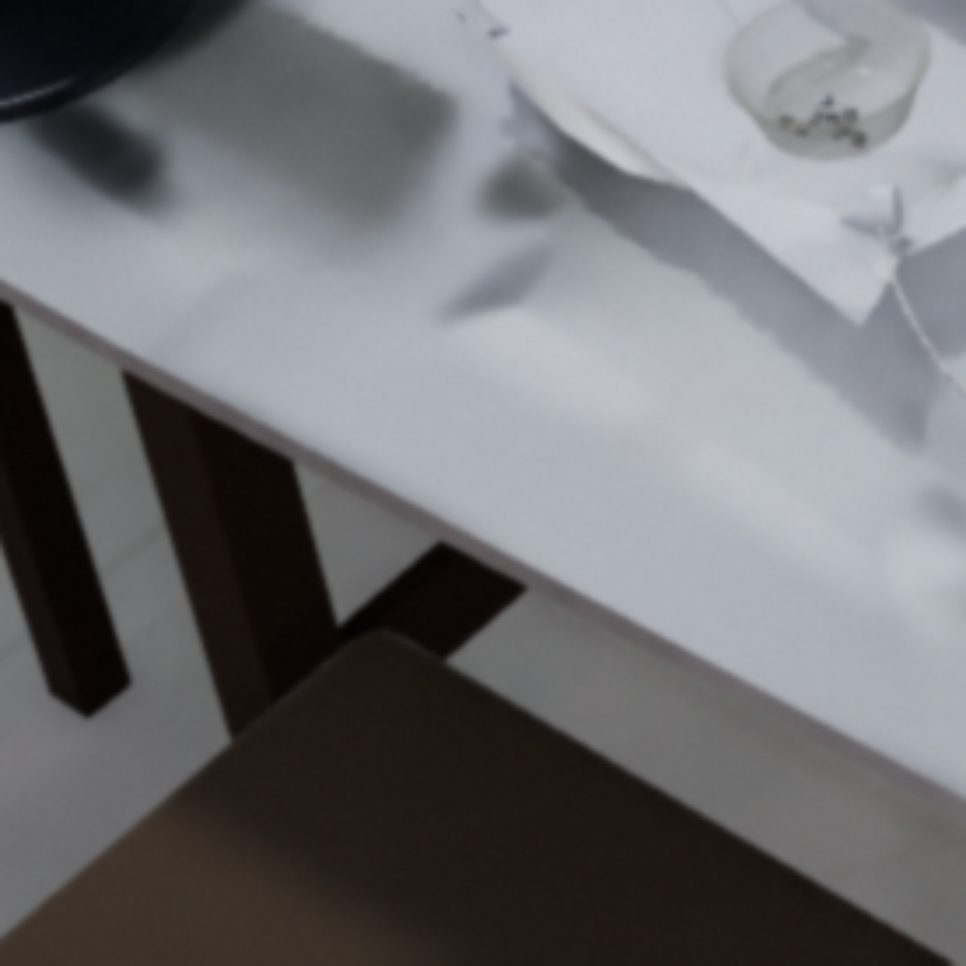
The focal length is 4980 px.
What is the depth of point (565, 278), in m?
2.295
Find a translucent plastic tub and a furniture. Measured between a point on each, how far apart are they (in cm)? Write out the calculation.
Translucent plastic tub: pixel (834, 36), depth ≈ 230.7 cm
Furniture: pixel (19, 484), depth ≈ 307.7 cm
Gap in the image plane ≈ 56.1 cm
Depth gap = 307.7 - 230.7 = 77.0 cm
Total distance = √(gap in the image plane² + depth gap²) = √(56.1² + 77.0²) = 95.3 cm
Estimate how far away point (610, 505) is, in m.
2.177
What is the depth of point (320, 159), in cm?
238.4
